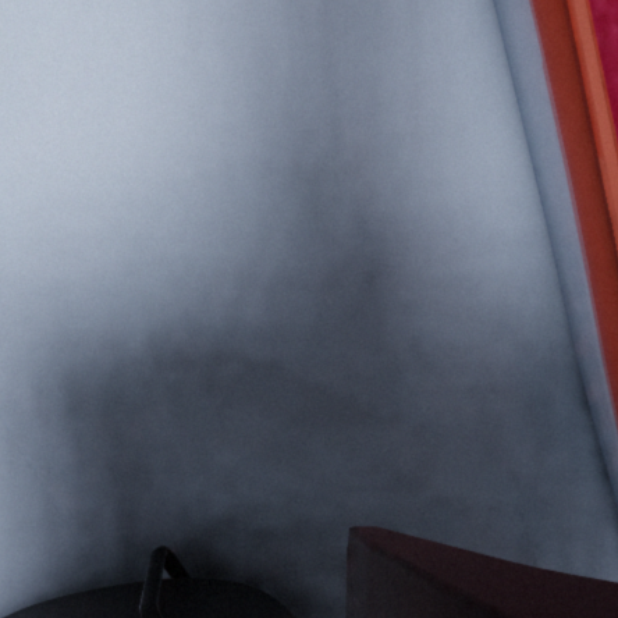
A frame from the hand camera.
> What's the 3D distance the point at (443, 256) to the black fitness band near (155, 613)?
65 mm.
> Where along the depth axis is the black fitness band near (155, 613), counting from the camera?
143 mm.
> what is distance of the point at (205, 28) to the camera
142 mm.
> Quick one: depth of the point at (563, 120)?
129 mm.
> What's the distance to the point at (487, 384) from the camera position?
158 mm.
